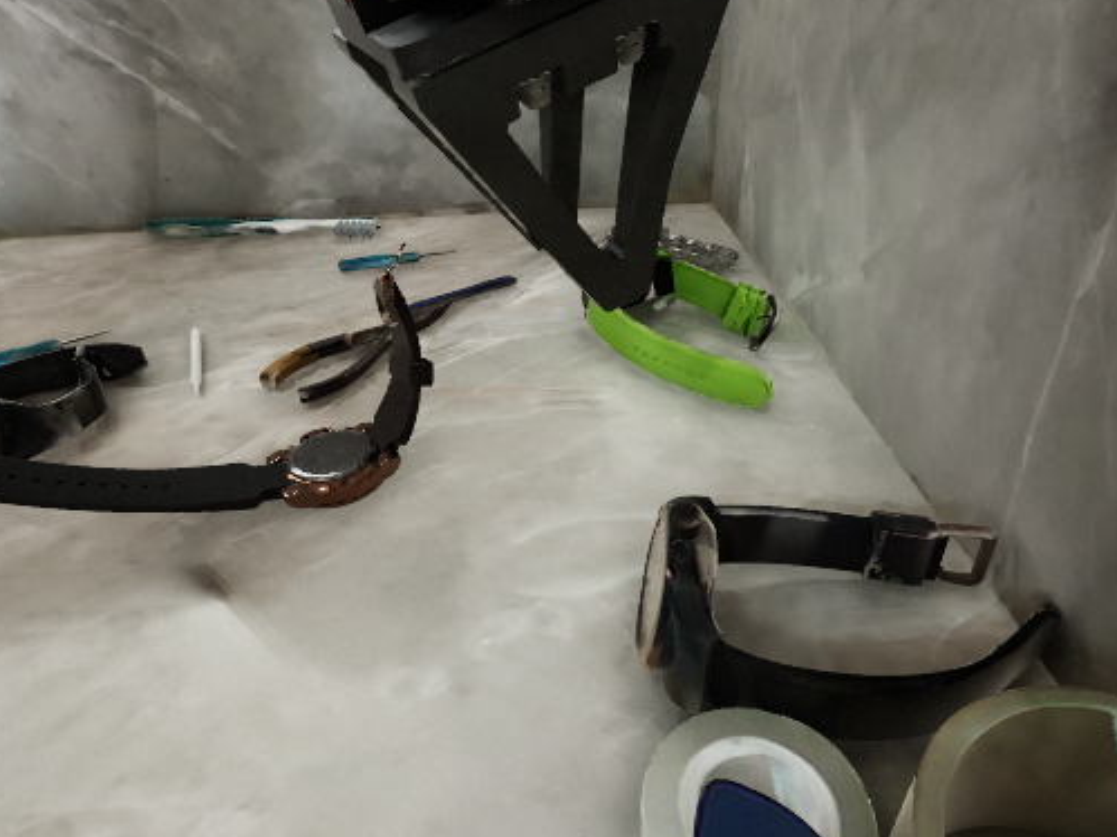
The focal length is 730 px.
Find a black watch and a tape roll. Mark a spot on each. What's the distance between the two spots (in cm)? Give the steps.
Black watch: at (679, 529), depth ≈ 19.4 cm
Tape roll: at (757, 739), depth ≈ 17.9 cm
Difference in the image plane ≈ 5.2 cm
Depth difference = 19.4 - 17.9 = 1.5 cm
Total distance = √(difference in the image plane² + depth difference²) = √(5.2² + 1.5²) = 5.4 cm
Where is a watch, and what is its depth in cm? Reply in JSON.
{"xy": [361, 455], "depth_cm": 29.4}
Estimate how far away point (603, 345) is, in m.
0.394
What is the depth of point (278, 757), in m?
0.200
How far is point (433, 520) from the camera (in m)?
0.280
